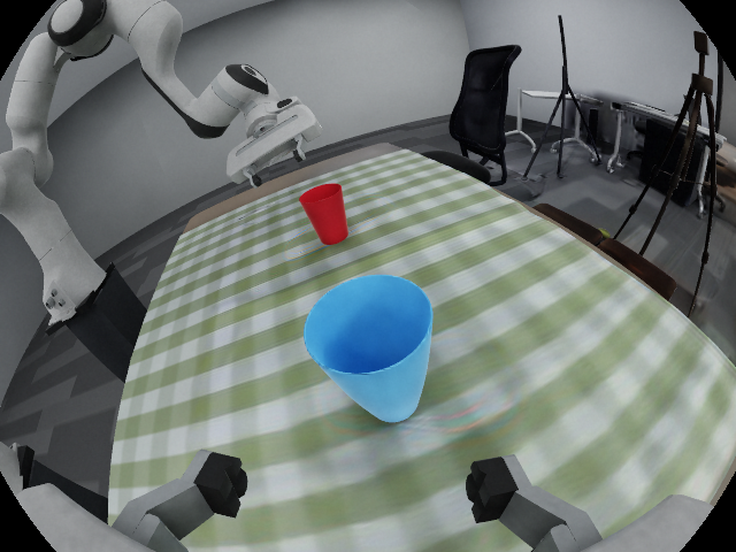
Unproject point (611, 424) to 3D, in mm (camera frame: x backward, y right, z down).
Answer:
(-152, 200, 122)

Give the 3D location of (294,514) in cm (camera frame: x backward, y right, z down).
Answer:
(-16.4, -5.7, 18.6)

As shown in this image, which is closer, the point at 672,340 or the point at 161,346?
the point at 672,340

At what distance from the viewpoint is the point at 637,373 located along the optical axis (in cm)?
17.2

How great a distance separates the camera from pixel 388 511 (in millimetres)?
158

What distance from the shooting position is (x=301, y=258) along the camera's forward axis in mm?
437

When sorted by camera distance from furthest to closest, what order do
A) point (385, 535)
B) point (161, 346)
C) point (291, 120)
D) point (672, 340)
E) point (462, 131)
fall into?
point (462, 131), point (291, 120), point (161, 346), point (672, 340), point (385, 535)

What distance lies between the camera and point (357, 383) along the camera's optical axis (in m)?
0.14

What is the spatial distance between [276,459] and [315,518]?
64 mm

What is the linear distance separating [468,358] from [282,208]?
528 millimetres

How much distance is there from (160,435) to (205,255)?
1.304 ft

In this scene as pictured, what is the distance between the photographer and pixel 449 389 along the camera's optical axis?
22.7 centimetres

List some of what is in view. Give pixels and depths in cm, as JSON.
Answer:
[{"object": "blue cup", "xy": [354, 327], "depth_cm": 20.8}, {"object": "chair", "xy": [488, 130], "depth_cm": 124.8}, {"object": "tripod", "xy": [634, 207], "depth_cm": 87.3}, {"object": "red cup", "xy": [330, 222], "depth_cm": 41.5}]

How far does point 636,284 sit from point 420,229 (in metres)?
0.32

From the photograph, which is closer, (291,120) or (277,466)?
(277,466)

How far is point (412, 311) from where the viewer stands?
0.19m

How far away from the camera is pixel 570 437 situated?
0.526ft

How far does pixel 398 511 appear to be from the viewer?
6.17 inches
